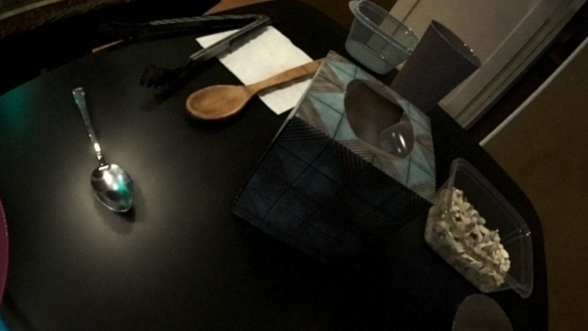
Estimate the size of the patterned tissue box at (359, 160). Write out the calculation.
True size ≈ 16.3 cm
Opposite edges: (301, 251), (401, 97)
Size in pixels = √((401 − 301)² + (251 − 97)²) = 184 px
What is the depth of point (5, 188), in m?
0.194
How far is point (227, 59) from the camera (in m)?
0.415
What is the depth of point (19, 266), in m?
0.172
